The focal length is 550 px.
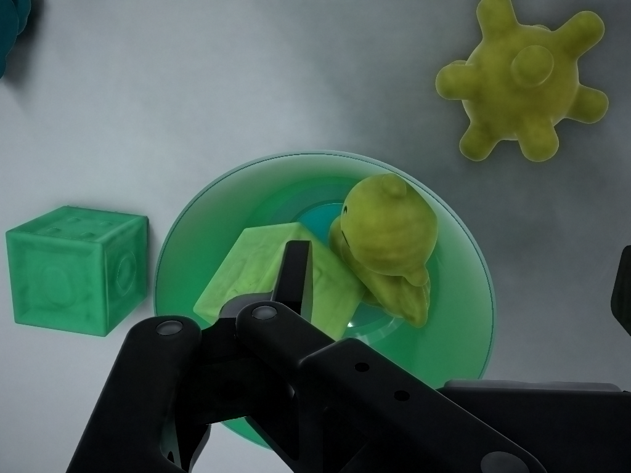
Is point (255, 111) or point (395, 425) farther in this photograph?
point (255, 111)

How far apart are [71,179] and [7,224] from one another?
0.186 ft

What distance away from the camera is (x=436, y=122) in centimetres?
29.0

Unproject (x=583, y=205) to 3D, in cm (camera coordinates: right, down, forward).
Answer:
(14.1, -1.6, 29.2)

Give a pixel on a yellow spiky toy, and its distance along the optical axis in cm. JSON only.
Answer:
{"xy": [525, 98], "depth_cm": 22.9}

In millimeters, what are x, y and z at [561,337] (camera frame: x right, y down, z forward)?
(140, 58, 317)

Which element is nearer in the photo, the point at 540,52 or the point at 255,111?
the point at 540,52

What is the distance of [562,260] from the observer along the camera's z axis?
30.3cm

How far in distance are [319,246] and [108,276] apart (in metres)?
0.119

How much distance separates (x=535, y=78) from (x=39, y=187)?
28.3 centimetres

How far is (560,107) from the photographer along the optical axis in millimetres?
234

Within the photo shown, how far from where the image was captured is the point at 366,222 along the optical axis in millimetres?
234

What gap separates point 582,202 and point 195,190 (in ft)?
0.697

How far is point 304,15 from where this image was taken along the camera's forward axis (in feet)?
0.931

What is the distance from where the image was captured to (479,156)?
25.3 centimetres

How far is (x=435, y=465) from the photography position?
7.2 centimetres

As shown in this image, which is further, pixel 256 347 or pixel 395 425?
pixel 256 347

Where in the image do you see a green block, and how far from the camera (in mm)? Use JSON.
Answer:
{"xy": [51, 271], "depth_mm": 291}

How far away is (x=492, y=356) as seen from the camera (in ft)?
1.073
